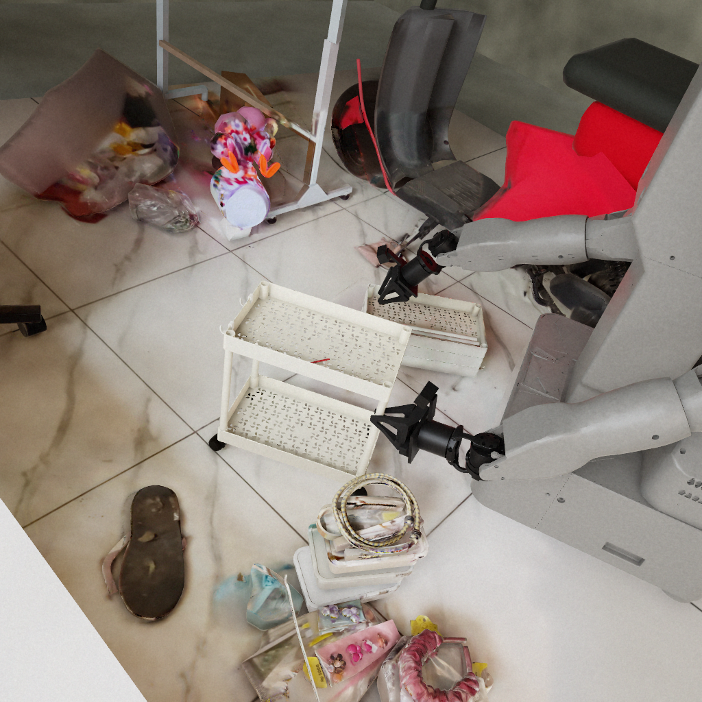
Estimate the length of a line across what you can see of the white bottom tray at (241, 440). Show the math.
Real span ~ 31.9 cm
Endpoints: (221, 400), (376, 440)
Span in pixels = sqrt((376 - 221)**2 + (440 - 400)**2) = 160 px
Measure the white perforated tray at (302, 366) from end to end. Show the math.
Real span ~ 32.9 cm
Endpoints: (239, 312), (400, 365)
Span in pixels = sqrt((400 - 239)**2 + (365 - 312)**2) = 169 px
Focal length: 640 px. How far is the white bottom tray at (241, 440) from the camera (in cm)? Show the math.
Distance = focal length * real span / span in pixels = 640 * 31.9 / 160 = 127.6 cm
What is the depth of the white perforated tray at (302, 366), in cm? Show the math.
Distance = focal length * real span / span in pixels = 640 * 32.9 / 169 = 124.6 cm
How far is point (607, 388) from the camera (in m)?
1.237
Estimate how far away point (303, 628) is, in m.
1.062
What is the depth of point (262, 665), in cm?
102.8
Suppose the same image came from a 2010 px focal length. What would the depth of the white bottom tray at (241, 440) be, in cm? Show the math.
Distance = focal length * real span / span in pixels = 2010 * 31.9 / 160 = 400.7 cm
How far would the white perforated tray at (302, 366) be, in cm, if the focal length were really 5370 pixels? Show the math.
Distance = focal length * real span / span in pixels = 5370 * 32.9 / 169 = 1045.4 cm
